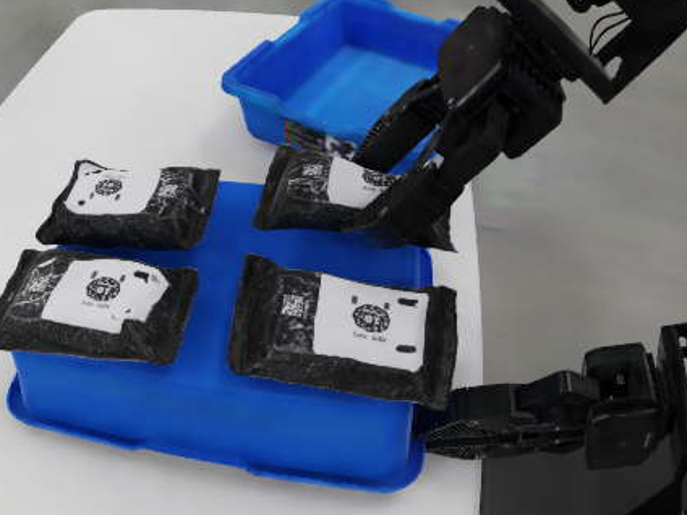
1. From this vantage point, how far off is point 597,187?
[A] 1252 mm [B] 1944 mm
[B] 1944 mm
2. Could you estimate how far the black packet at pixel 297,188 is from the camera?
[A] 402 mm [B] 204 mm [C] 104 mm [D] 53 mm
[A] 402 mm
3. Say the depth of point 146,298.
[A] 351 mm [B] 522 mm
[A] 351 mm
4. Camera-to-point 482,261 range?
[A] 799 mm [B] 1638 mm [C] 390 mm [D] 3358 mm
[B] 1638 mm
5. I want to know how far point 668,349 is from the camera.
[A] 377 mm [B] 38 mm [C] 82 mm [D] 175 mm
[A] 377 mm
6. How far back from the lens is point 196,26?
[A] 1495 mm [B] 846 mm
[B] 846 mm
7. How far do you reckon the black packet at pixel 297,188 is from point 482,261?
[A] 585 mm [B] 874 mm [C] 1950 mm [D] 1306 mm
[D] 1306 mm
